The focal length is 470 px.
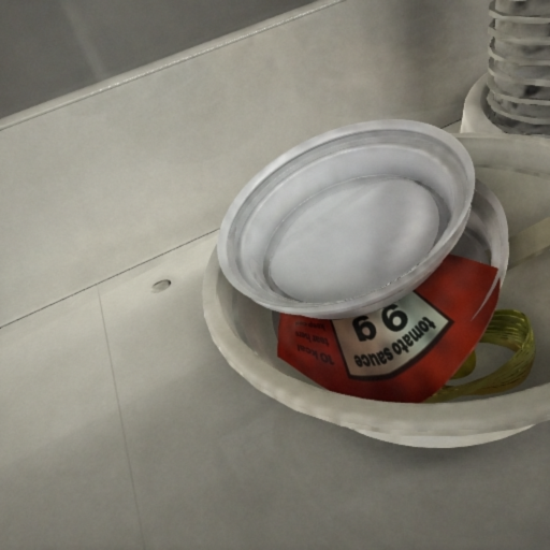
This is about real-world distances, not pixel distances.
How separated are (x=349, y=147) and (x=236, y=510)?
14.4 centimetres

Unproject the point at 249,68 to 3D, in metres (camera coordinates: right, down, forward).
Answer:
(-0.014, -0.118, 0.268)

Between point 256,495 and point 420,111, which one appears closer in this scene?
point 256,495

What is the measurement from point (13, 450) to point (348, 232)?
0.171 m

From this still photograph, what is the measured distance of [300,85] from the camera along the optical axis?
11.22 inches

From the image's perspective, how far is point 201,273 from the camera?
0.275m

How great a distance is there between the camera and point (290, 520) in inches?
5.94

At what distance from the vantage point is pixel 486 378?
15.8 centimetres

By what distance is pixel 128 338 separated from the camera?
245 mm

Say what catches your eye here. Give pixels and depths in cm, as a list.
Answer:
- round white container [345,227]: 17.9 cm

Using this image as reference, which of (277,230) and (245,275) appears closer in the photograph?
(245,275)

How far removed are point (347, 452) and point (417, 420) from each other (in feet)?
0.212

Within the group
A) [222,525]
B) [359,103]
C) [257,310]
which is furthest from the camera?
[359,103]

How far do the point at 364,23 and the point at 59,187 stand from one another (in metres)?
0.202

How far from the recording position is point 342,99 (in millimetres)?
300

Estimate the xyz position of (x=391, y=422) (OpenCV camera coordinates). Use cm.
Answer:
(2.7, 3.4, 10.9)

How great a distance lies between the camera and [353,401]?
0.115 m

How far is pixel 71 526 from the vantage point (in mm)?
169
